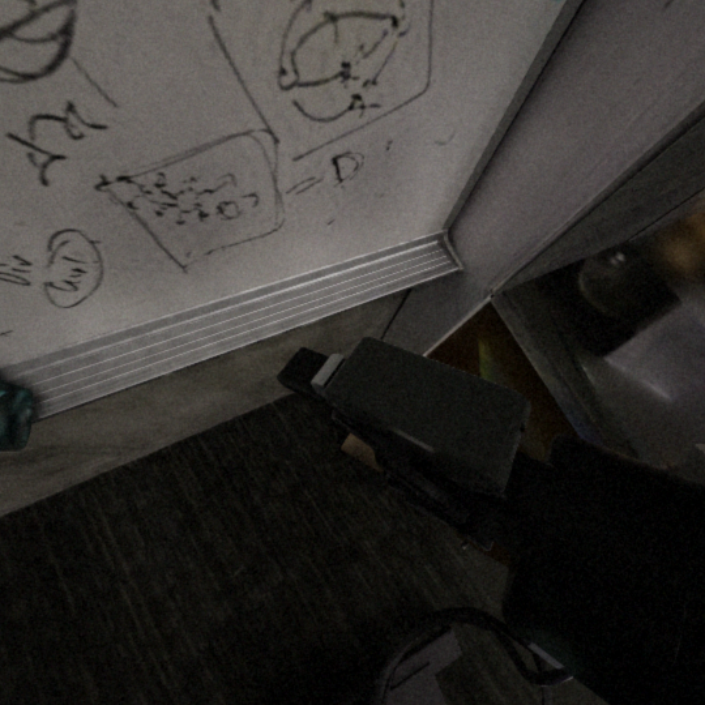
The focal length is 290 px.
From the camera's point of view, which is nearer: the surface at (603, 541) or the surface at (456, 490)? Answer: surface at (603, 541)
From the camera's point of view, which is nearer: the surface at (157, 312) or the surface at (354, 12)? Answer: surface at (354, 12)
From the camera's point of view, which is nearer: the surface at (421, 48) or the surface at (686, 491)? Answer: surface at (686, 491)
